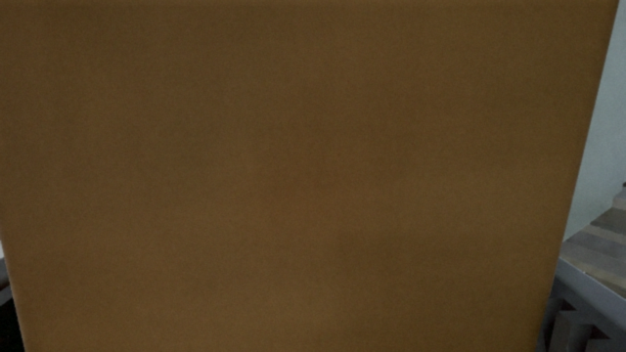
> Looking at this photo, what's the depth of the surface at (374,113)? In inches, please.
1.2in
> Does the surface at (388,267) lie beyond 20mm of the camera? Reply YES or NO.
YES
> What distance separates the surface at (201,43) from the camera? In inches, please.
1.0in
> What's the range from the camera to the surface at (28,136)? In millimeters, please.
26mm
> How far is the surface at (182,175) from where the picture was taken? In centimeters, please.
2.8cm
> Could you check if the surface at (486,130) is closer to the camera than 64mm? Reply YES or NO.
YES
